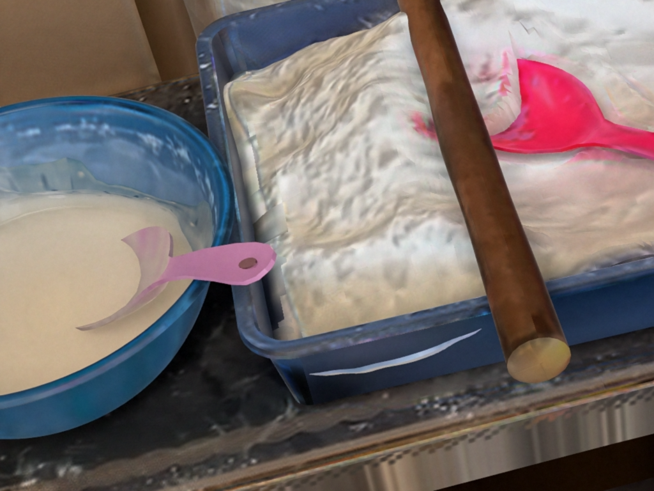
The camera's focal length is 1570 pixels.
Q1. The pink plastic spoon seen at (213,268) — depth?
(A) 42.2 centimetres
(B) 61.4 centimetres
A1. B

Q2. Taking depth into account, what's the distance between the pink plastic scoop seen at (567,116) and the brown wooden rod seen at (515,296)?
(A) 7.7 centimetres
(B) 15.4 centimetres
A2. B

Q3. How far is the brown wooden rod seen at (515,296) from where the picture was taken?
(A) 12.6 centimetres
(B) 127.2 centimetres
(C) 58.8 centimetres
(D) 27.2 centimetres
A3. C

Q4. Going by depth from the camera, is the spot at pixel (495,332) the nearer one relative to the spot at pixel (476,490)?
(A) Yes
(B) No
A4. A

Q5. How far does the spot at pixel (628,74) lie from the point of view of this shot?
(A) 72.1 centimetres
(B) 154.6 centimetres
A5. A

